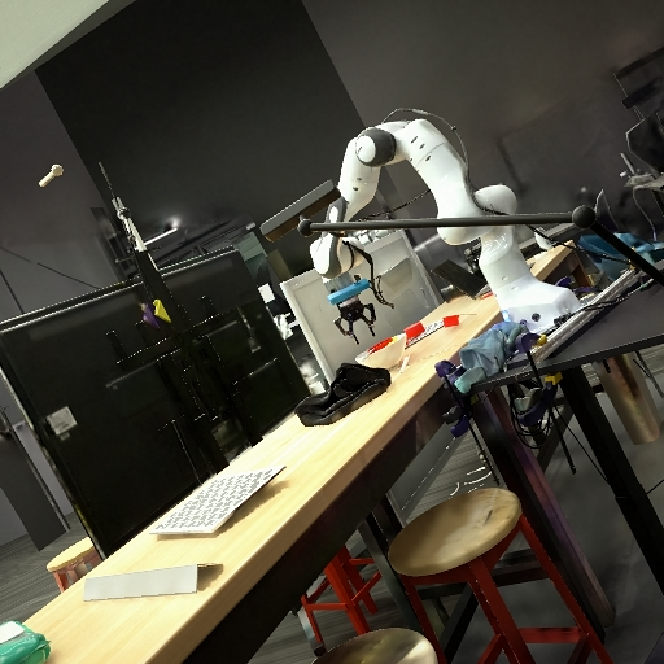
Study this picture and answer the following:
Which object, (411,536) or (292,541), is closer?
(292,541)

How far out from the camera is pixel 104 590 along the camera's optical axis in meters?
1.208

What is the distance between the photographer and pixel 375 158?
182.2 cm

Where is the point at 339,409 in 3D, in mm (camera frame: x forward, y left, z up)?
(1746, -18, -195)

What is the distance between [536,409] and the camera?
4.716ft

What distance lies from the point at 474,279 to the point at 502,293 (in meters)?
1.264

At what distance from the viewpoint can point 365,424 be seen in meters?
1.539

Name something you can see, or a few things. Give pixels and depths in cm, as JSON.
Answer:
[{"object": "checkered calibration plate", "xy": [191, 518], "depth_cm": 139.4}, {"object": "grey-blue cloth", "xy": [484, 362], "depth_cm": 161.0}, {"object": "white tray", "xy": [157, 579], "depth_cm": 108.3}, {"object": "stool", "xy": [457, 529], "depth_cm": 154.9}, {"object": "black cloth", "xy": [366, 387], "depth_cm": 179.4}]

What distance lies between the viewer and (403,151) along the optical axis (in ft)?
5.953

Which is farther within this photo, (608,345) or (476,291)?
(476,291)

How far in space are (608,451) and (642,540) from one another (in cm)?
25.4

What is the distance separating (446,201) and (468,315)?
0.770m

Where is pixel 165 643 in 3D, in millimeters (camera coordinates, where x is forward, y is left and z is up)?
(873, 211, -394)

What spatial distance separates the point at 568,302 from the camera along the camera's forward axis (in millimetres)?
1687

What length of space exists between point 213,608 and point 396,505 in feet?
5.969

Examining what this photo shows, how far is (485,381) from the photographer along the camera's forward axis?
63.09 inches

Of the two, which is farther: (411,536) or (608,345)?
(411,536)

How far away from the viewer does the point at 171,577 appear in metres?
1.053
